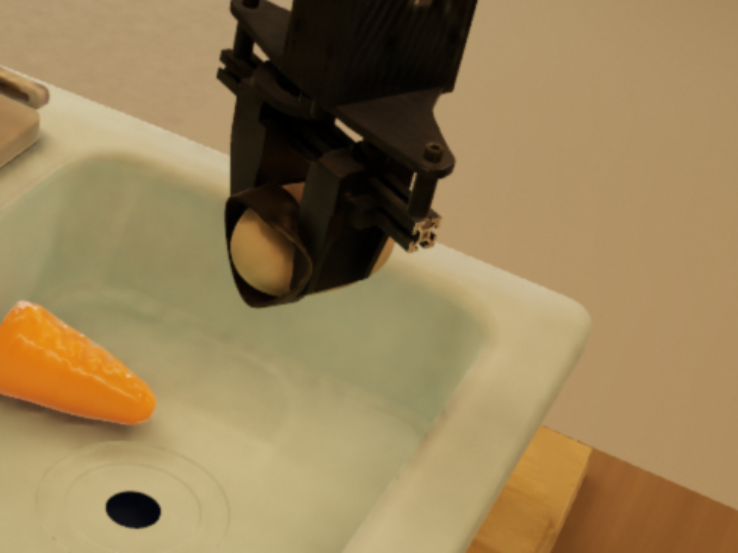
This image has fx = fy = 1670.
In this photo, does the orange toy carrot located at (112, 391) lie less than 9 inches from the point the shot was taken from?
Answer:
no
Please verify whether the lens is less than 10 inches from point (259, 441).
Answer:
no
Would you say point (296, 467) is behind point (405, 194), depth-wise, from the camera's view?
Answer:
yes
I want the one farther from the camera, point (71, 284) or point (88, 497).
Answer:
point (71, 284)
